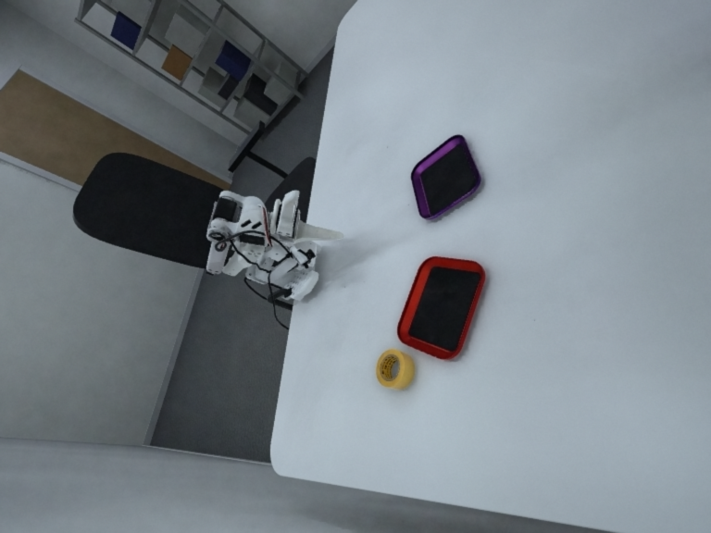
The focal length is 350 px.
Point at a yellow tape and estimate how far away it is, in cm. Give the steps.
Location: (408, 370)
Opposite edges: (376, 364), (414, 374)
Span in pixels = sqrt((414 - 376)^2 + (374 - 364)^2) = 39 px
Real span ≈ 4.5 cm
Distance = focal length * real span / span in pixels = 350 * 4.5 / 39 = 40.4 cm
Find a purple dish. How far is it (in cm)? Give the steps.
Location: (439, 189)
Opposite edges: (414, 196), (473, 157)
Span in pixels = sqrt((473 - 414)^2 + (196 - 157)^2) = 71 px
Real span ≈ 8.9 cm
Distance = focal length * real span / span in pixels = 350 * 8.9 / 71 = 43.9 cm
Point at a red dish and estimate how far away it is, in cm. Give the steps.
Location: (435, 325)
Opposite edges: (424, 352), (456, 258)
Span in pixels = sqrt((456 - 424)^2 + (352 - 258)^2) = 99 px
Real span ≈ 11.0 cm
Distance = focal length * real span / span in pixels = 350 * 11.0 / 99 = 38.9 cm
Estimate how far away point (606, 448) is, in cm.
23.9
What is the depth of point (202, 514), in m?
0.43
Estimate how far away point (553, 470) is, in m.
0.26
